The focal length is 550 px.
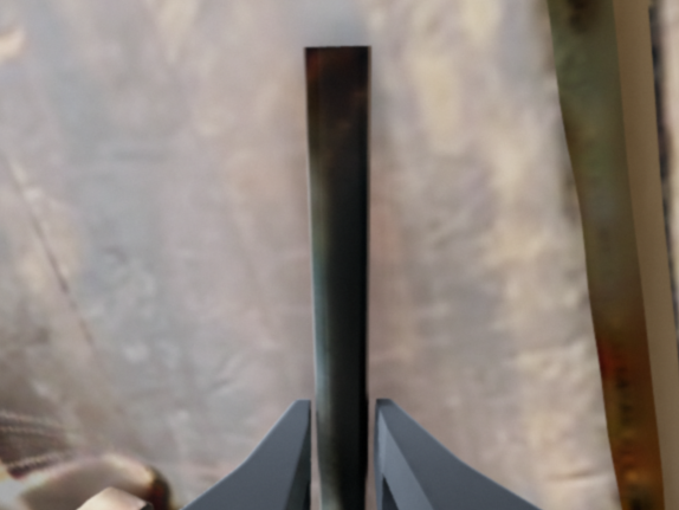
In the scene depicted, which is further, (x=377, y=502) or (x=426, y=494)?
(x=377, y=502)

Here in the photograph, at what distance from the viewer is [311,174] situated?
3.17 inches

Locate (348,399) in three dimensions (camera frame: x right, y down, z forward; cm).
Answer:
(0.1, 2.5, 9.5)

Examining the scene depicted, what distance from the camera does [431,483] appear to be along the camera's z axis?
0.208 feet

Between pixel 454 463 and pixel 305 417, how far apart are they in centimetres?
2.8

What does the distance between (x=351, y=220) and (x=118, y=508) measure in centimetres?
9.6

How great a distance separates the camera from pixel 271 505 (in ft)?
0.187

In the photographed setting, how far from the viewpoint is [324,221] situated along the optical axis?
0.083 meters

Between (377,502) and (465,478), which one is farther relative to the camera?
(377,502)

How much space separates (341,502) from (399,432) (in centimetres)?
3.1

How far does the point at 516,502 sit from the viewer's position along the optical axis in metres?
0.059

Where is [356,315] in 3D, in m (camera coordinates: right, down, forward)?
(0.003, 0.010, 0.088)

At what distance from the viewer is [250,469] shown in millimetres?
67

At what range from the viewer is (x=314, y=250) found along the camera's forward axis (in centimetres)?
8.5

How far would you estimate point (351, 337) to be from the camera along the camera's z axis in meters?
0.090

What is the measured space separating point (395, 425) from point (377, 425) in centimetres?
1.5

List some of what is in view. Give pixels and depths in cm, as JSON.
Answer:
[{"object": "flat file", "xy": [338, 184], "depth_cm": 8.0}]
